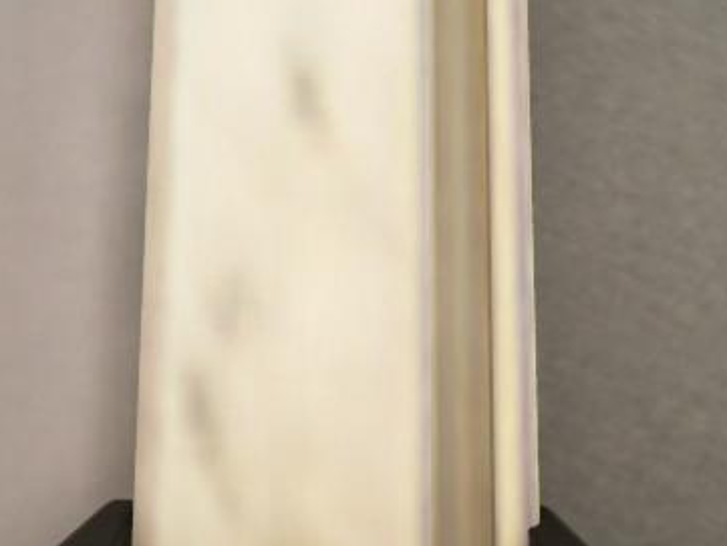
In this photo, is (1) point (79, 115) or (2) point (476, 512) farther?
(1) point (79, 115)

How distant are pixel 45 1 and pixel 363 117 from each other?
0.168 feet

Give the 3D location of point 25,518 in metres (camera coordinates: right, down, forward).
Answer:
(-0.038, 0.028, 0.125)

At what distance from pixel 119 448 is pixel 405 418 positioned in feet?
0.128

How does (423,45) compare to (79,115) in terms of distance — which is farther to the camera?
(79,115)

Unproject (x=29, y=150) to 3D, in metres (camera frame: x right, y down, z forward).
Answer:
(-0.040, -0.015, 0.135)

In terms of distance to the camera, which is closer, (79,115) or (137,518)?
(137,518)

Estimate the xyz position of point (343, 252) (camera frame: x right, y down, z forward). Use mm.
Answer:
(-2, -2, 109)

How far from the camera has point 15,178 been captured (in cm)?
13.4

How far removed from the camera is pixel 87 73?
0.452ft

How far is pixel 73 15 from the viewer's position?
0.139 metres

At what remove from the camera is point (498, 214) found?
11.0 centimetres

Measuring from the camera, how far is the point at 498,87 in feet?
0.372

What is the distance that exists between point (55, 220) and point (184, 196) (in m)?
0.029

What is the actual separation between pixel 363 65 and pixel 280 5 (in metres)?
0.011

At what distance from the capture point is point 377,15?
0.115 meters

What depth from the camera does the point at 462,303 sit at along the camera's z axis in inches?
4.50

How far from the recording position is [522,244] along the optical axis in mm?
109

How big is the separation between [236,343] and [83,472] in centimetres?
3.2

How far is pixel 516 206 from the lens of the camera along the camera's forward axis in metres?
0.110
